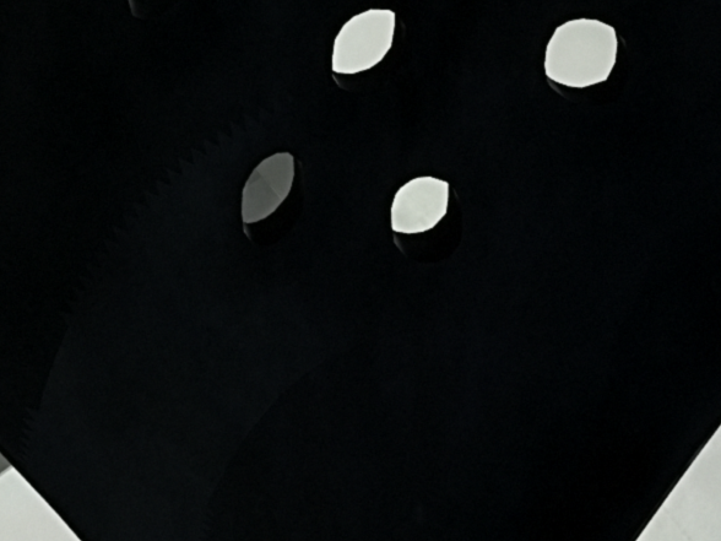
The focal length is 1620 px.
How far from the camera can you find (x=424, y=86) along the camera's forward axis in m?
0.111

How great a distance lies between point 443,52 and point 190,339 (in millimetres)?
25

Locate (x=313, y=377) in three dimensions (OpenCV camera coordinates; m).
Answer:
(-0.003, 0.008, 0.118)

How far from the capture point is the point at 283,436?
0.383 ft

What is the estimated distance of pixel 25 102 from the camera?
0.283 feet

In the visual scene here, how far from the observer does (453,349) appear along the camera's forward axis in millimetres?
123

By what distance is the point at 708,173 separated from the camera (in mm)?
114

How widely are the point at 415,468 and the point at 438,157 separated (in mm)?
26

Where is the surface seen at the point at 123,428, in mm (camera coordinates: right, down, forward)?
(-15, 10, 101)

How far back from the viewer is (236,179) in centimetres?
10.6

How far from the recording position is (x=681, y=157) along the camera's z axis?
0.114 metres

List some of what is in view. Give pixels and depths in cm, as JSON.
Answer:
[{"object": "black slotted spoon", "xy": [229, 476], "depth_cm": 11.2}]

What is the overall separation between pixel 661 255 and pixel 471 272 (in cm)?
1.4

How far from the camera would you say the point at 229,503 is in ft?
0.368
